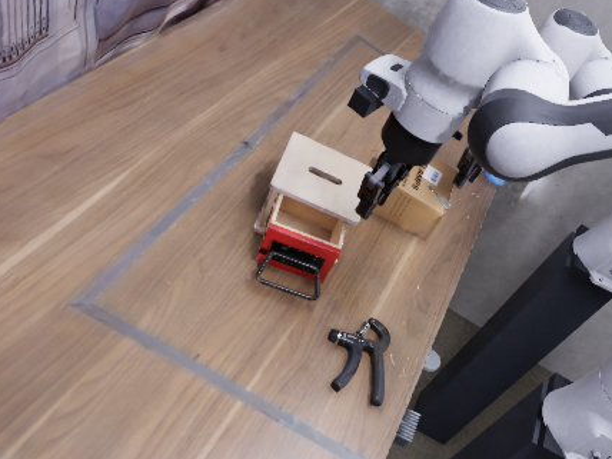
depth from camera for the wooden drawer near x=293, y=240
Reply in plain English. Depth: 965 mm.
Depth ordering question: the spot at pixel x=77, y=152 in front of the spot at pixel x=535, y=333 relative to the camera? Yes
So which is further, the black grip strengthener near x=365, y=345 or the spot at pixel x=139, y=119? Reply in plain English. The farther one is the spot at pixel x=139, y=119.
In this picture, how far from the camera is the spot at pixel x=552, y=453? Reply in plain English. 918 mm.
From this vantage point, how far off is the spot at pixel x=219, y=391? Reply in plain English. 854 mm from the camera.
